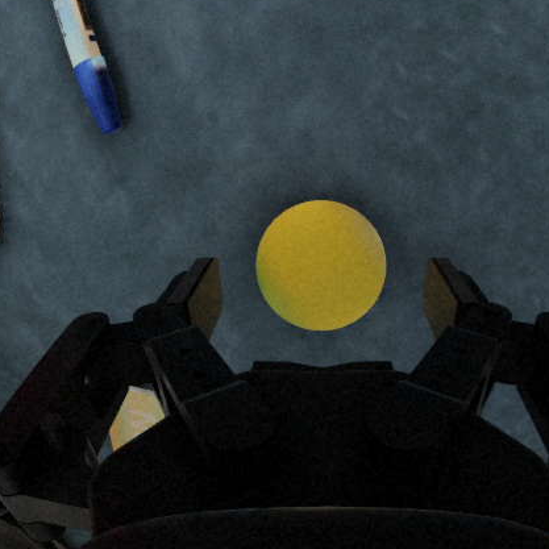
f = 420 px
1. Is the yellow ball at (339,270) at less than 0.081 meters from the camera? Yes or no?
no
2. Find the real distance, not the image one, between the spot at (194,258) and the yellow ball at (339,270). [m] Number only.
0.084
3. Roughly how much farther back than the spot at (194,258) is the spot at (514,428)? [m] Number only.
0.030
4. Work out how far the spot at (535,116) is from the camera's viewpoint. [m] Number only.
0.152
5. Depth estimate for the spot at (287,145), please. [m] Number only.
0.172
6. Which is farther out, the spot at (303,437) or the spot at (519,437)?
spot at (519,437)
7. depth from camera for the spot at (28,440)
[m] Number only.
0.069
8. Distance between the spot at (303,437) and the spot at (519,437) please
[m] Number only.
0.239
